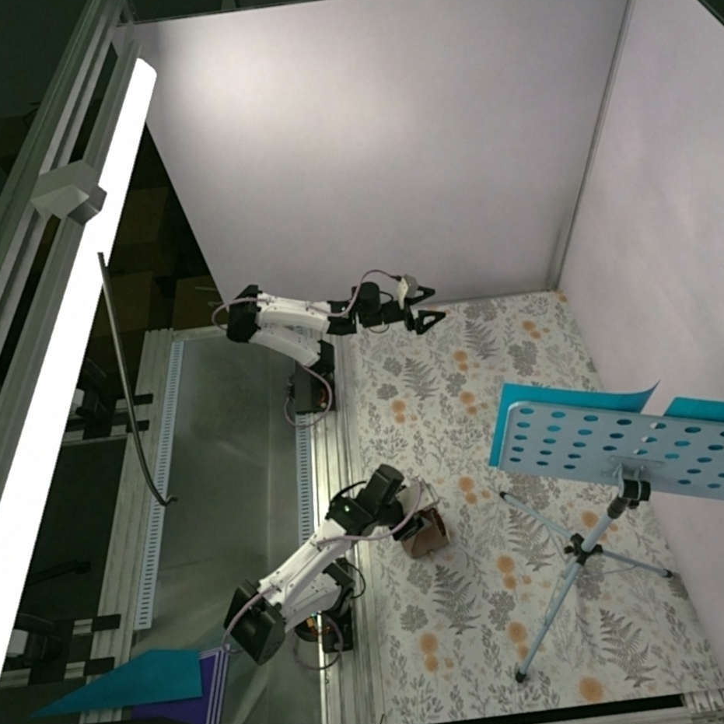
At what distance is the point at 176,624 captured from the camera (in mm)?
1348

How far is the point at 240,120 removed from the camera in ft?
4.260

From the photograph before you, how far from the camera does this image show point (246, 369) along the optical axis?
1.749 meters

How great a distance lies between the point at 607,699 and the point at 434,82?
135.7 centimetres

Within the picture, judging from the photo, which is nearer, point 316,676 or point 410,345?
point 316,676

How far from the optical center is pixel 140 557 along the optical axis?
1445mm

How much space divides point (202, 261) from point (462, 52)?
1.542 meters

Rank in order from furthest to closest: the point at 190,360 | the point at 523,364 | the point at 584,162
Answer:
the point at 190,360, the point at 523,364, the point at 584,162

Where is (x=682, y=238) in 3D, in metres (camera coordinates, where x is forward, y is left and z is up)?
(1.099, -0.621, 0.240)

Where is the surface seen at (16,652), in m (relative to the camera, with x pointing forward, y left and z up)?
(1.225, 0.723, -0.607)

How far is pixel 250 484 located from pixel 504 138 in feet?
3.579

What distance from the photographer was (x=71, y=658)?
6.736ft

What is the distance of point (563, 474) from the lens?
0.968 meters

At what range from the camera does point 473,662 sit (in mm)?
1246

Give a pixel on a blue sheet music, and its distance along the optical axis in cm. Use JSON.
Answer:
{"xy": [635, 406], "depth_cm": 76.7}

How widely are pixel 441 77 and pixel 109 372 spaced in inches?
67.26

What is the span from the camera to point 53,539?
231.4cm

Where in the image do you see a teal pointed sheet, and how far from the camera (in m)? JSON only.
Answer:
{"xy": [180, 671], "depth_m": 1.268}

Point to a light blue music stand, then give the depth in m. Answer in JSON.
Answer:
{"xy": [645, 467], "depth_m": 0.883}

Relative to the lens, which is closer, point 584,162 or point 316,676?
point 316,676
